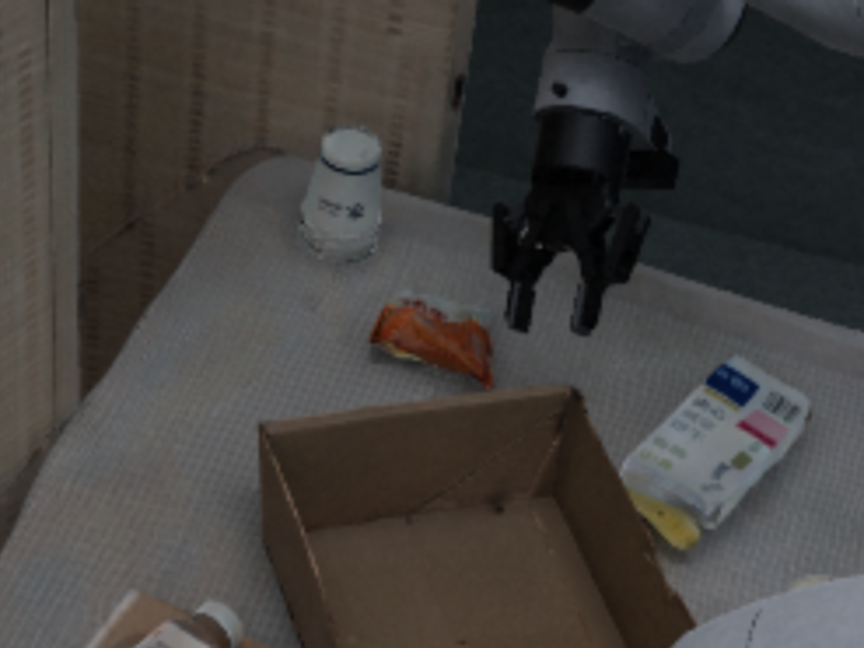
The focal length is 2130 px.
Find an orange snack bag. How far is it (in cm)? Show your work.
Pixel: (463, 327)
Opposite edges: (381, 311), (492, 350)
Size in pixels = sqrt((492 - 381)^2 + (350 - 311)^2) = 118 px
Real size ≈ 10.5 cm
Depth = focal length * real size / size in pixels = 2130 * 10.5 / 118 = 189.5 cm
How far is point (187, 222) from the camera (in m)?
2.181
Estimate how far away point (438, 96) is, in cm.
204.0
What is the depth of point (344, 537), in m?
1.726
